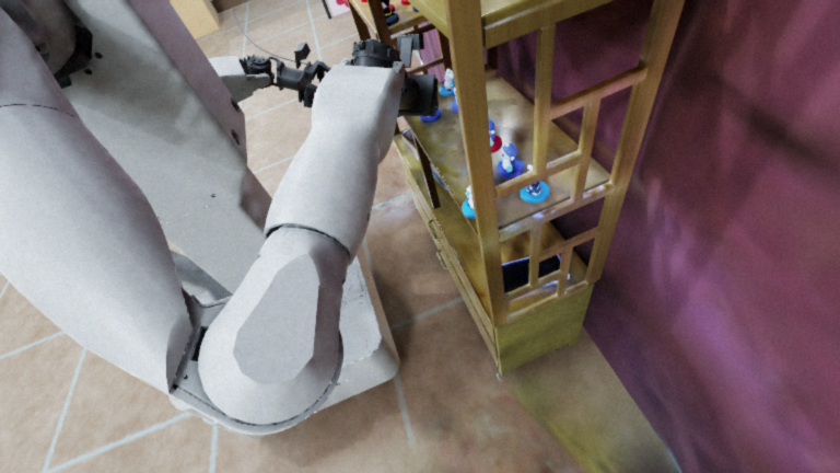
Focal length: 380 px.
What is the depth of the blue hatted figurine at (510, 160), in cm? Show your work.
True size ≈ 5.5 cm
Endpoints: (510, 143), (510, 177)
Size in pixels = 177 − 143 = 34 px
Depth = focal length × true size / size in pixels = 380 × 5.5 / 34 = 61.5 cm
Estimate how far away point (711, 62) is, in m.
0.402
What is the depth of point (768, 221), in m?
0.399
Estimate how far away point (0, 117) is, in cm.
29.3
